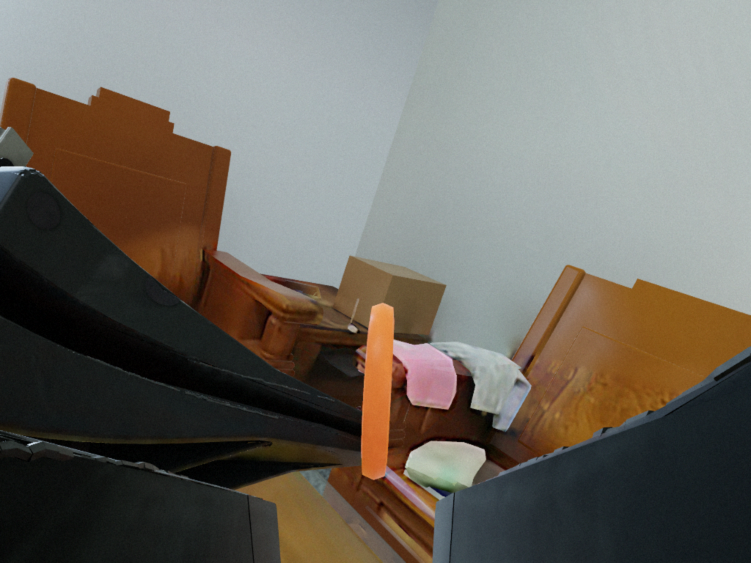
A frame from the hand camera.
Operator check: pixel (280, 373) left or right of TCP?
left
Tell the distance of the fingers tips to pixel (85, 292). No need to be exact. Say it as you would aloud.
eight centimetres
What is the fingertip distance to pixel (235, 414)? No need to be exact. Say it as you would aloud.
seven centimetres
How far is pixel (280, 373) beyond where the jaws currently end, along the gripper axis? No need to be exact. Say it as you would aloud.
eight centimetres
